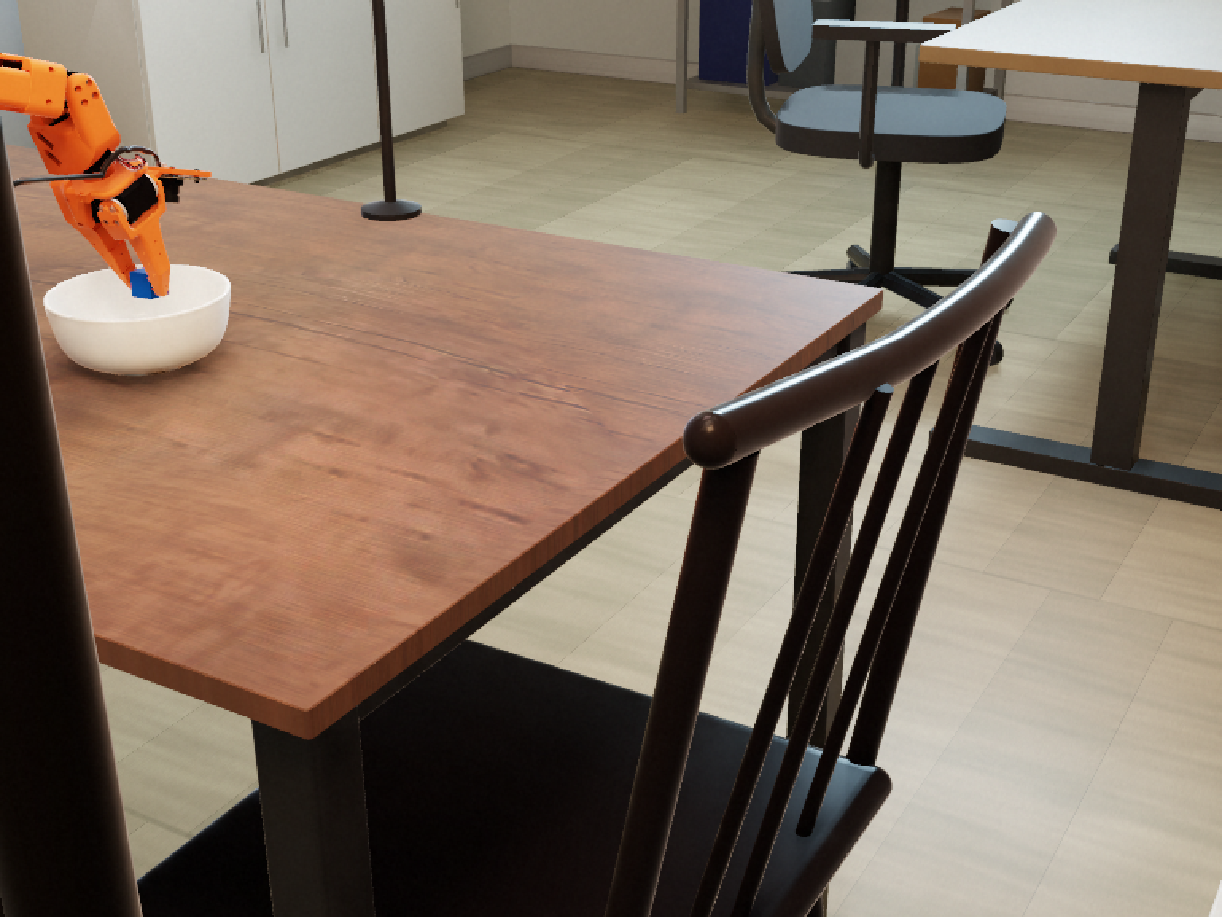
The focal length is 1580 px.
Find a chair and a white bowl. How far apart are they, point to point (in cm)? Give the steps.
Chair: at (487, 801), depth ≈ 118.4 cm
White bowl: at (139, 339), depth ≈ 112.8 cm
Offset in the image plane ≈ 41.9 cm
Depth offset = 118.4 - 112.8 = 5.6 cm
Straight-line distance = √(offset in the image plane² + depth offset²) = √(41.9² + 5.6²) = 42.3 cm
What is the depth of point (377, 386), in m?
1.152
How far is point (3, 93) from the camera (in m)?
1.005
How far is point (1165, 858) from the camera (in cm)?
182.9
